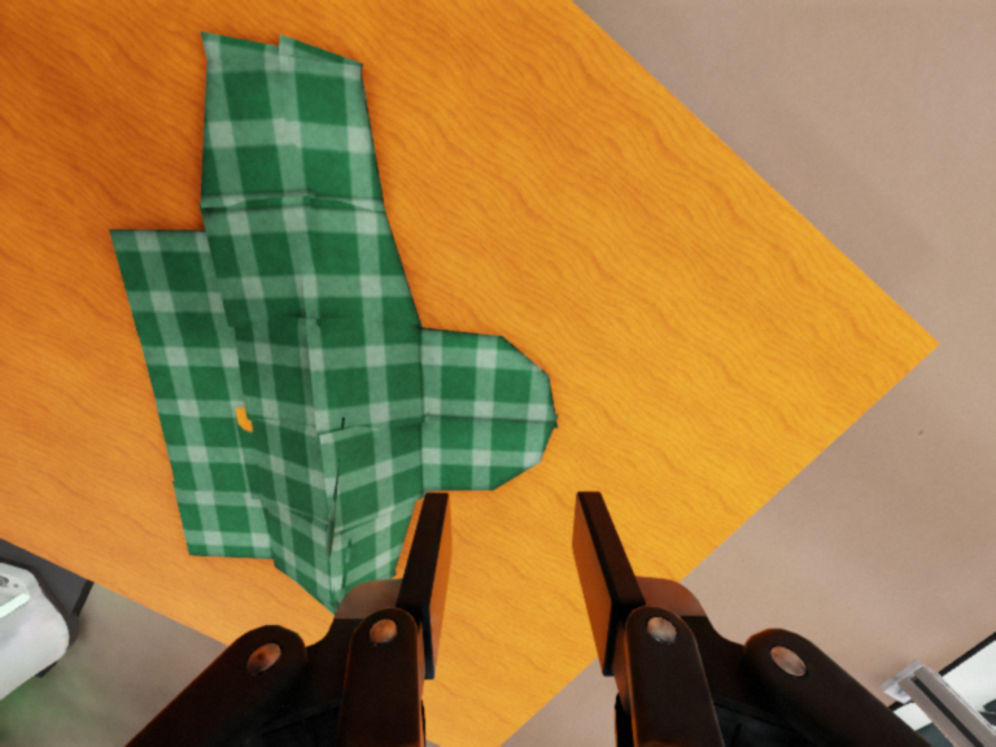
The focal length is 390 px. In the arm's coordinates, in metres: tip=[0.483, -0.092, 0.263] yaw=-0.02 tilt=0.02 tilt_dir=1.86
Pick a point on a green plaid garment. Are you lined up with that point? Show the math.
Green plaid garment: pixel (274, 413)
Spot straight below the gripper: (505, 361)
Gap right in the image: about -0.164 m
Gap up in the image: about -0.032 m
Image right, in the arm's axes = (cos(yaw), sin(yaw)) = (cos(-0.02), sin(-0.02)) = (1.000, -0.020)
Image up, in the arm's axes = (-sin(yaw), cos(yaw)) = (0.020, 1.000)
Move = gap right * image right + gap up * image up = -0.164 * (1.000, -0.020) + (-0.032) * (0.020, 1.000) = (-0.165, -0.029) m
New position = tip + move = (0.483, -0.092) + (-0.165, -0.029) = (0.318, -0.121) m
Distance to move = sqrt((-0.165)^2 + (-0.029)^2) = 0.168 m
Lined up (within 0.02 m)? 0.168 >= 0.02, so no
